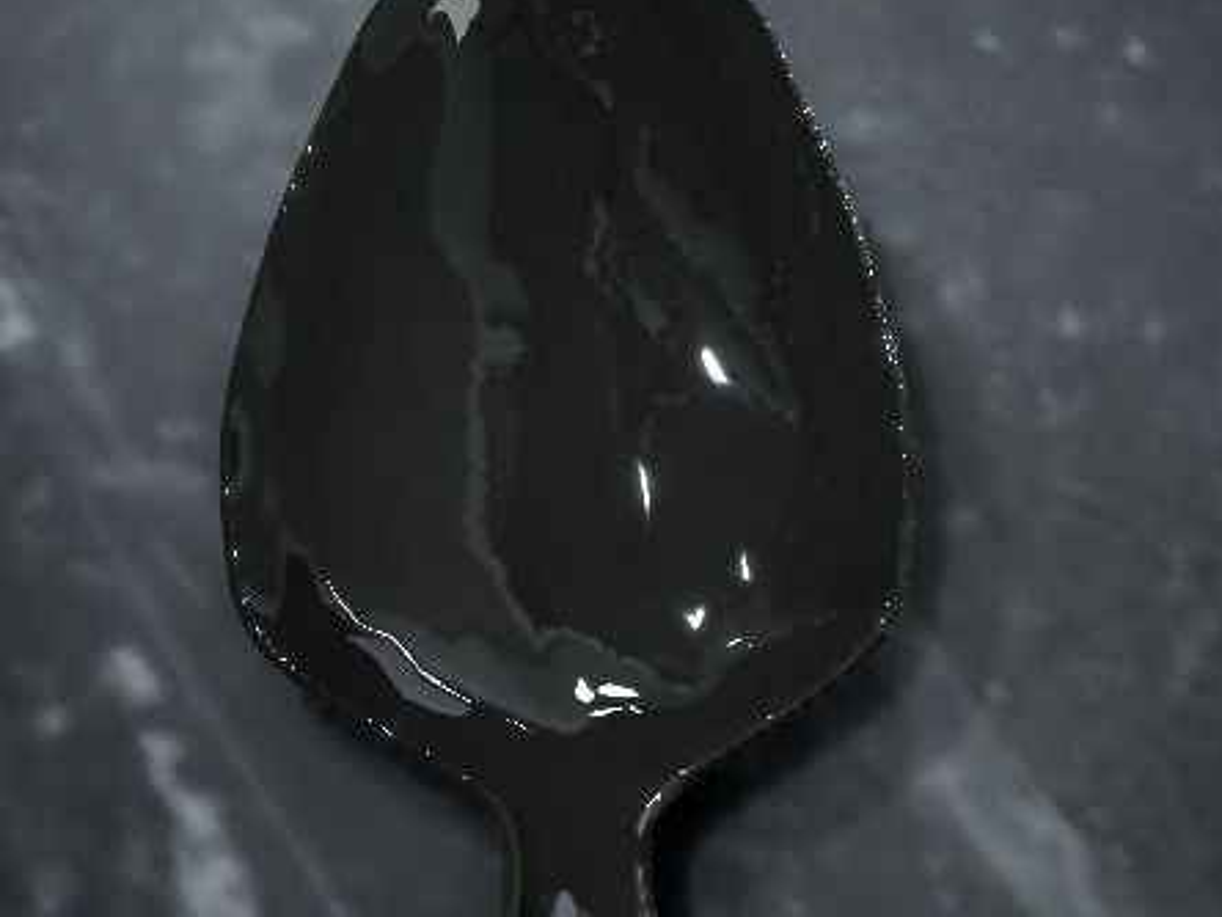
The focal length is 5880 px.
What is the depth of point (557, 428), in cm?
50.0
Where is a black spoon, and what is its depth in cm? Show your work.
Location: (626, 268)
Endpoints: (223, 421), (910, 421)
Size in the image = 910 - 223 = 687 px
Real size ≈ 5.7 cm
Distance from the camera = focal length · real size / size in the image = 5880 · 5.7 / 687 = 48.8 cm
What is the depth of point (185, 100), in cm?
52.4
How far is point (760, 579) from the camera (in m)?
0.49
